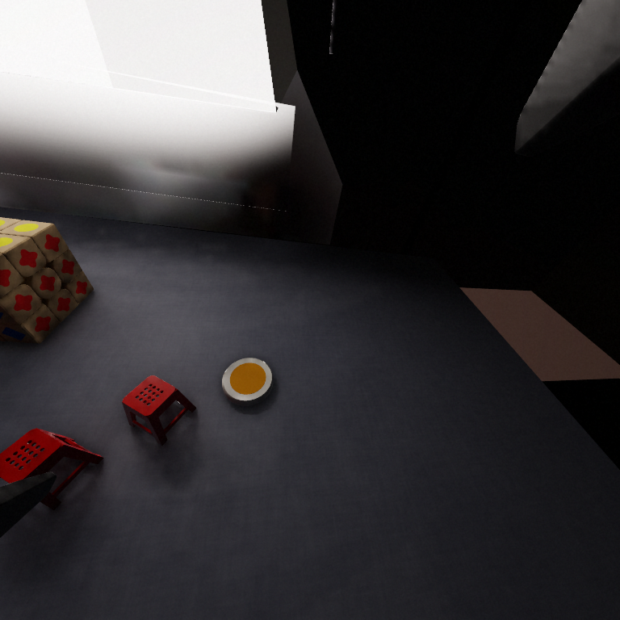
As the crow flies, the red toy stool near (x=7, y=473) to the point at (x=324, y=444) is 20.2 centimeters.
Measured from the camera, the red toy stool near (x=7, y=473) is 13.8 centimeters away.
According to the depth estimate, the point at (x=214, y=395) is 22.8 centimeters from the camera.
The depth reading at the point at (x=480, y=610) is 15.4 centimeters.
